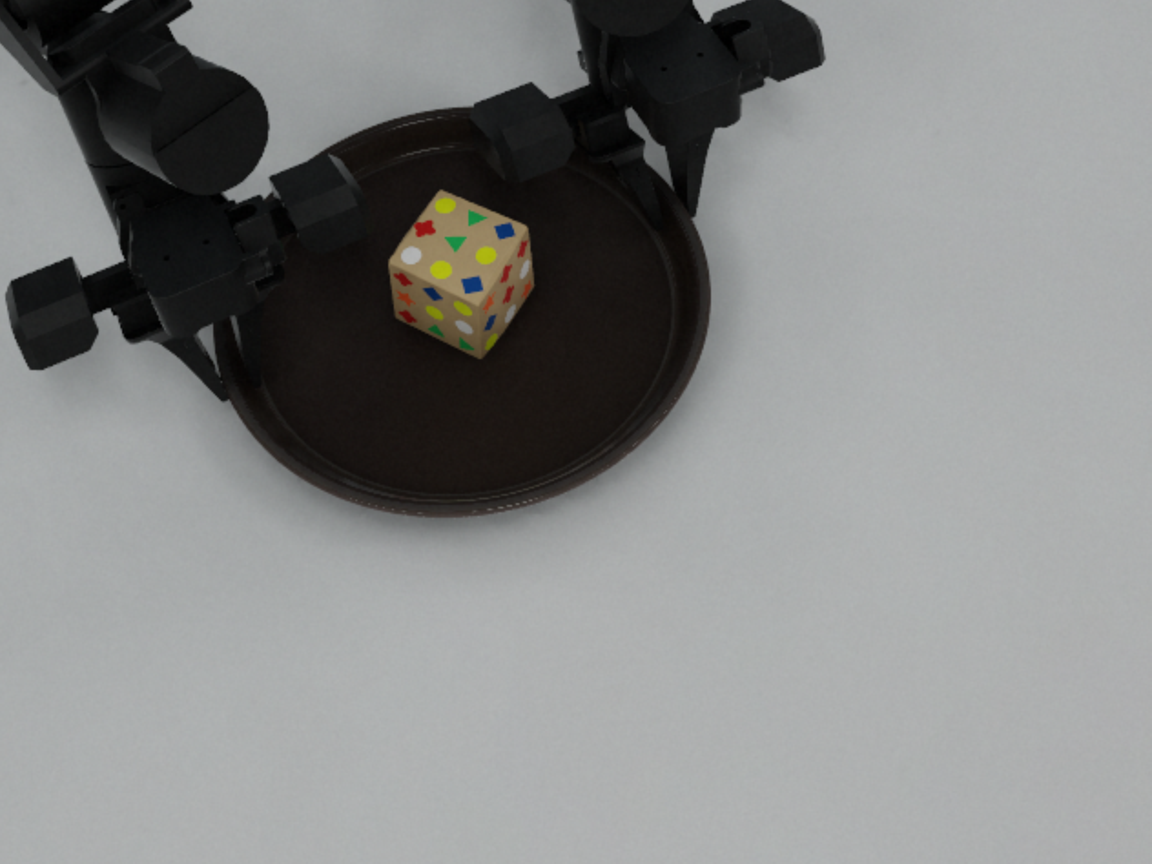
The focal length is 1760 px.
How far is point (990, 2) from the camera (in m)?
1.083
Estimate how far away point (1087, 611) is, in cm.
84.5
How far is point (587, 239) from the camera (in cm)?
98.9
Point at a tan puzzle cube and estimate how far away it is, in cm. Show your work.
Pixel: (476, 270)
Opposite edges: (430, 335), (492, 211)
Apparent size = sqrt((492 - 430)^2 + (335 - 211)^2) = 139 px
True size ≈ 7.6 cm
Depth = focal length * true size / apparent size = 1760 * 7.6 / 139 = 96.2 cm
